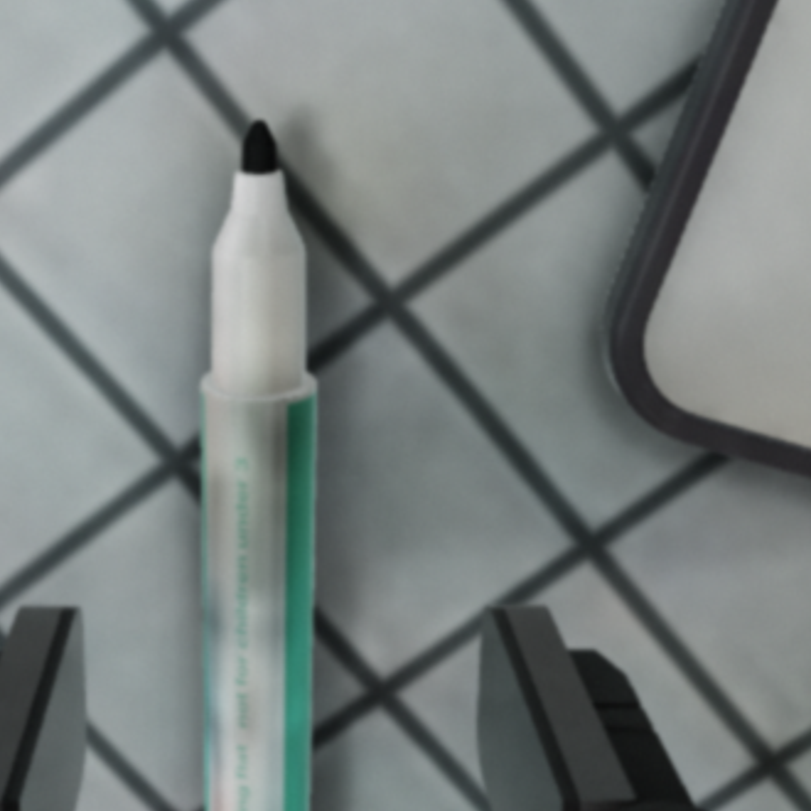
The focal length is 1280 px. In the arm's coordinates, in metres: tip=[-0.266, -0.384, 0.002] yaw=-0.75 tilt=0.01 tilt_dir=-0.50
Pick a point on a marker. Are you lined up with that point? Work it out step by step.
Marker: at (261, 411)
Going straight down, the gripper lands at: (277, 598)
Gap right in the image ≈ -0.001 m
Gap up in the image ≈ 0.026 m
Image right, in the arm's axes = (cos(yaw), sin(yaw)) = (cos(-0.75), sin(-0.75)) = (0.732, -0.682)
Image up, in the arm's axes = (-sin(yaw), cos(yaw)) = (0.682, 0.732)
Move = gap right · image right + gap up · image up = -0.001 · (0.732, -0.682) + 0.026 · (0.682, 0.732) = (0.017, 0.020) m
New position = tip + move = (-0.266, -0.384) + (0.017, 0.020) = (-0.249, -0.364) m
Distance to move = √(0.017² + 0.020²) = 0.026 m
Lined up (within 0.02 m)? 0.026 ≥ 0.02, so no
